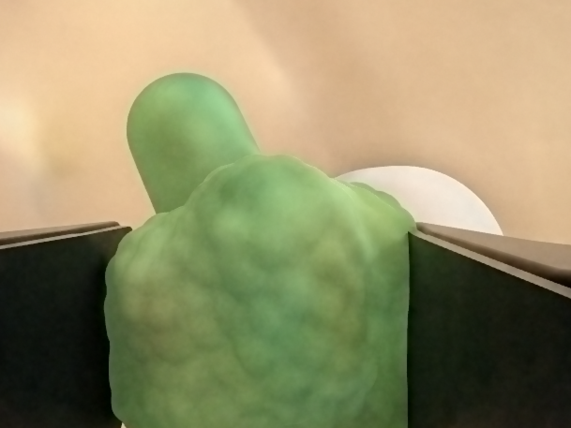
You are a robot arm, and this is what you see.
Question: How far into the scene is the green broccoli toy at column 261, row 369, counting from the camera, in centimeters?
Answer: approximately 8.6cm

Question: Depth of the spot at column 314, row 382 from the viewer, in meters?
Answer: approximately 0.087m

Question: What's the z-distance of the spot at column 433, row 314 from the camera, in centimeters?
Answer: approximately 7.6cm

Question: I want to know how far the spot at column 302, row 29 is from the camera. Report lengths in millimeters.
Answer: approximately 159mm

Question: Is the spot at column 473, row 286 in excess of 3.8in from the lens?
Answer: no

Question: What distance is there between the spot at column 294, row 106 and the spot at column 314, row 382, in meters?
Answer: approximately 0.080m

